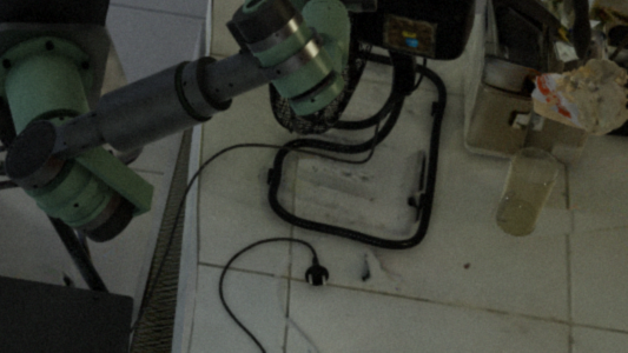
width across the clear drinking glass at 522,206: 0.2 ft
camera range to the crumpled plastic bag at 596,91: 14.7 ft
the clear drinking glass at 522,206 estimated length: 0.4 ft
